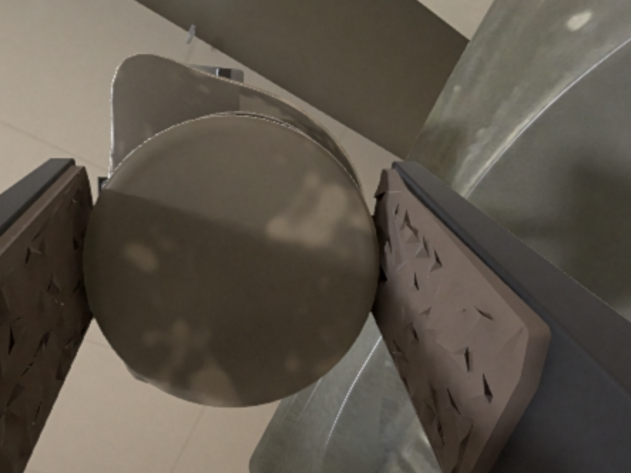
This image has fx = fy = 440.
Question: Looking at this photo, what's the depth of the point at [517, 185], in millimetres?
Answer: 383 millimetres

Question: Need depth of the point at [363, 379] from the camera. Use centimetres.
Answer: 39.1 centimetres

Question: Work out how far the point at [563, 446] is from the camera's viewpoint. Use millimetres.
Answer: 39 millimetres

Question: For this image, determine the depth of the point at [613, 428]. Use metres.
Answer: 0.035 metres

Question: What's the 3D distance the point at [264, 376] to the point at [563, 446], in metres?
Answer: 0.045 metres

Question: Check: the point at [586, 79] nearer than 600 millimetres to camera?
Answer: yes

